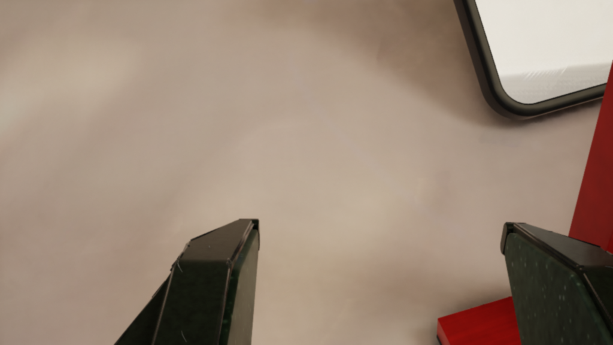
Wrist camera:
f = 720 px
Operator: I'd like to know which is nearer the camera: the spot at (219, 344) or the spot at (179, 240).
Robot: the spot at (219, 344)
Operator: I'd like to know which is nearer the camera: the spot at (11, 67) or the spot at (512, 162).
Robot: the spot at (512, 162)
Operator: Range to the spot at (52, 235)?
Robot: about 24.8 cm
